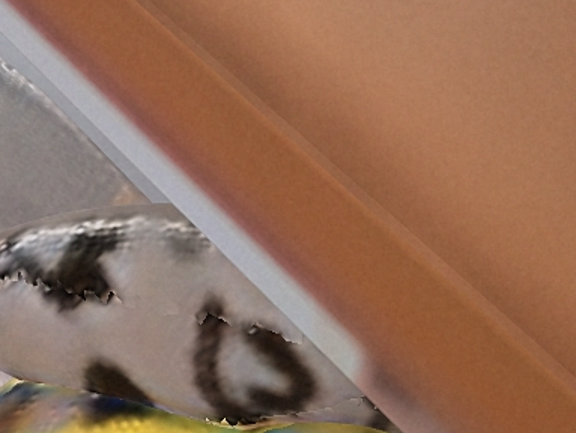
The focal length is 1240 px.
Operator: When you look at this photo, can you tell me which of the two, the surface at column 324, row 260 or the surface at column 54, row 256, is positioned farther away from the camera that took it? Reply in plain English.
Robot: Checking the surface at column 324, row 260 against the surface at column 54, row 256, the farther from the camera turns out to be the surface at column 54, row 256.
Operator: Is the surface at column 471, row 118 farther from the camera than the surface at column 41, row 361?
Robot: Nope.
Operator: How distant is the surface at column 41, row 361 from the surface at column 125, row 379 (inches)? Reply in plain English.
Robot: The estimated distance from the surface at column 41, row 361 to the surface at column 125, row 379 is 0.9 inches.
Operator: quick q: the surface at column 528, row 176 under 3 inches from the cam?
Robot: Nope.
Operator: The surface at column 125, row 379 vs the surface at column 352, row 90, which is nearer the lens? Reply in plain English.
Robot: Of the surface at column 125, row 379 and the surface at column 352, row 90, the camera is closer to the surface at column 352, row 90.
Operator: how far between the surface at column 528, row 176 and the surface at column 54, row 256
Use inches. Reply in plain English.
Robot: The straight-line distance between the surface at column 528, row 176 and the surface at column 54, row 256 is 7.5 inches.
